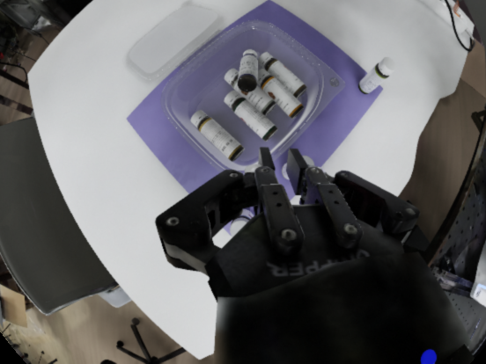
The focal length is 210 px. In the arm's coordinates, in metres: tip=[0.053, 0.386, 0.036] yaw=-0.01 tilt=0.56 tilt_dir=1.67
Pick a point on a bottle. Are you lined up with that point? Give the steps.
Bottle: at (294, 104)
Spot straight below the gripper: (268, 168)
Offset right in the image: about 0.032 m
Offset up in the image: about 0.079 m
Image right, in the arm's axes = (cos(yaw), sin(yaw)) = (cos(-0.01), sin(-0.01)) = (1.000, -0.010)
Image up, in the arm's axes = (-sin(yaw), cos(yaw)) = (0.010, 1.000)
Move = offset right * image right + offset up * image up = 0.032 * (1.000, -0.010) + 0.079 * (0.010, 1.000) = (0.033, 0.079) m
Target = tip + move = (0.053, 0.386) + (0.033, 0.079) = (0.086, 0.465) m
Distance to move = sqrt(0.033^2 + 0.079^2) = 0.086 m
Lined up (within 0.02 m)? 0.086 >= 0.02, so no
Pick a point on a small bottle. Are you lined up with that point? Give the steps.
Small bottle: at (276, 69)
Spot straight below the gripper: (268, 168)
Offset right in the image: about 0.010 m
Offset up in the image: about 0.131 m
Image right, in the arm's axes = (cos(yaw), sin(yaw)) = (cos(-0.01), sin(-0.01)) = (1.000, -0.010)
Image up, in the arm's axes = (-sin(yaw), cos(yaw)) = (0.010, 1.000)
Move = offset right * image right + offset up * image up = 0.010 * (1.000, -0.010) + 0.131 * (0.010, 1.000) = (0.011, 0.131) m
Target = tip + move = (0.053, 0.386) + (0.011, 0.131) = (0.064, 0.517) m
Distance to move = sqrt(0.011^2 + 0.131^2) = 0.131 m
Lined up (within 0.02 m)? 0.131 >= 0.02, so no
